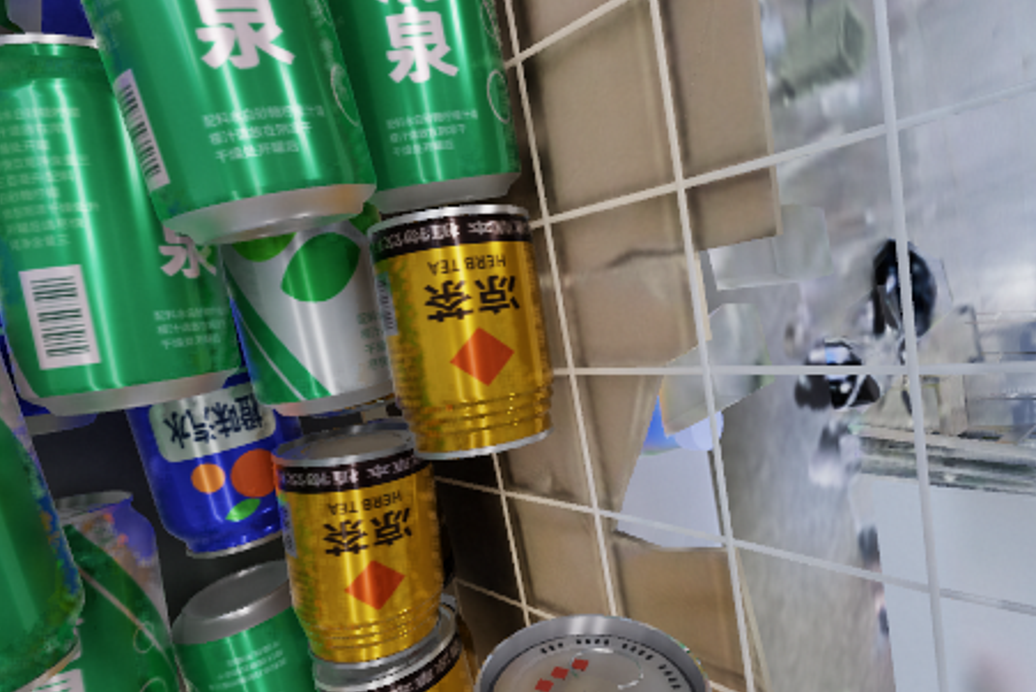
the gold can near (x=451, y=295)_width: 2.5 inches
approx. length of the gold can near (x=451, y=295): 3.6 inches
the gold can near (x=451, y=295) camera distance: 9.0 inches
